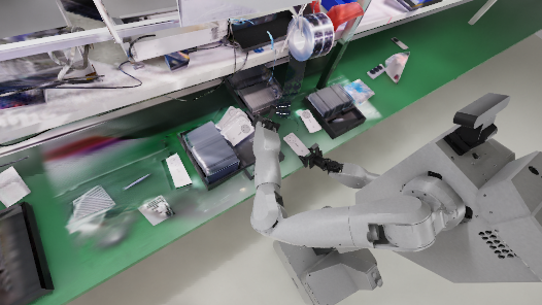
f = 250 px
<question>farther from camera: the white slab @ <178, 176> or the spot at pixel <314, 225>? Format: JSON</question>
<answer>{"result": "white slab @ <178, 176>"}</answer>
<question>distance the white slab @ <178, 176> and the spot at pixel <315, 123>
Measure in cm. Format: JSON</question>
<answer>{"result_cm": 86.9}</answer>
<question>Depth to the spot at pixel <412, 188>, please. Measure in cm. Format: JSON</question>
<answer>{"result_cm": 68.5}</answer>
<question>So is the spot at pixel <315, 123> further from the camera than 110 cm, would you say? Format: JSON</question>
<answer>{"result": true}</answer>
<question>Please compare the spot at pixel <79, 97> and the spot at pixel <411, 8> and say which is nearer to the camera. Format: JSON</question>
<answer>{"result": "spot at pixel <79, 97>"}</answer>
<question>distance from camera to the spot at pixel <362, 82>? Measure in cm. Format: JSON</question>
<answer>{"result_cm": 182.4}</answer>
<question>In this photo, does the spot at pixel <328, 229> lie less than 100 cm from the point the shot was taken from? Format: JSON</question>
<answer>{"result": true}</answer>
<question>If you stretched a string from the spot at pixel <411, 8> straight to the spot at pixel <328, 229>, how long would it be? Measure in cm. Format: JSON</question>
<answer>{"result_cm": 161.9}</answer>
